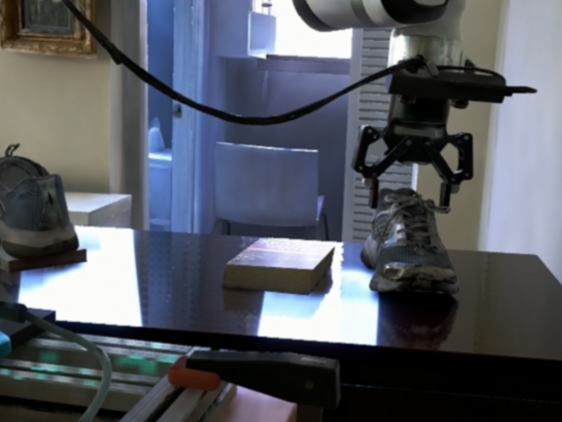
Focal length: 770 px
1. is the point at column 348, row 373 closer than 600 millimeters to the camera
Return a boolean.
False
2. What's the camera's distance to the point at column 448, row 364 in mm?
About 727 millimeters
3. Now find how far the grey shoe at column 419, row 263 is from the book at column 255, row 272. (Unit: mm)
About 194 millimeters
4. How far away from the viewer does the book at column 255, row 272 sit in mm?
About 914 millimeters
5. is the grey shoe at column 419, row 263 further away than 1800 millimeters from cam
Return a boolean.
False
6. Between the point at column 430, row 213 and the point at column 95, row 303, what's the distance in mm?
About 423 millimeters
